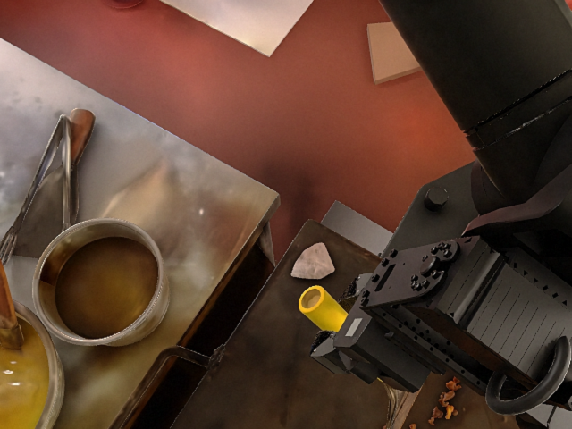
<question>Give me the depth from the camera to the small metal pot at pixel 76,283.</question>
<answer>Roughly 68.5 centimeters</answer>
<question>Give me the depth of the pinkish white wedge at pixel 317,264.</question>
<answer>Roughly 71.4 centimeters</answer>
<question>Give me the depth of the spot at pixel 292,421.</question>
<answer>Roughly 64.7 centimeters</answer>
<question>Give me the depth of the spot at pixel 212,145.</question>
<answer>Roughly 184.6 centimeters</answer>
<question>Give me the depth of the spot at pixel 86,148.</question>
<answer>Roughly 82.9 centimeters</answer>
